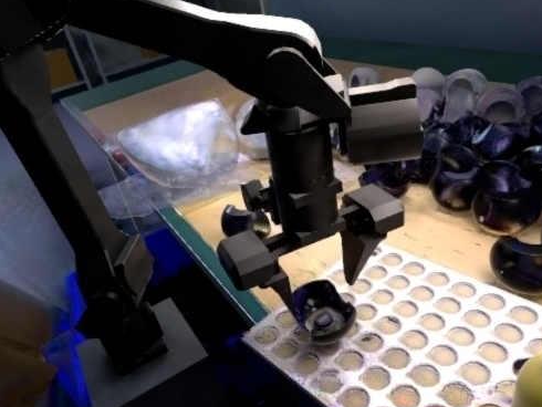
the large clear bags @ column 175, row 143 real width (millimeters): 235
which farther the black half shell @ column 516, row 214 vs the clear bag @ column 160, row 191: clear bag
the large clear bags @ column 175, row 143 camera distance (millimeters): 932
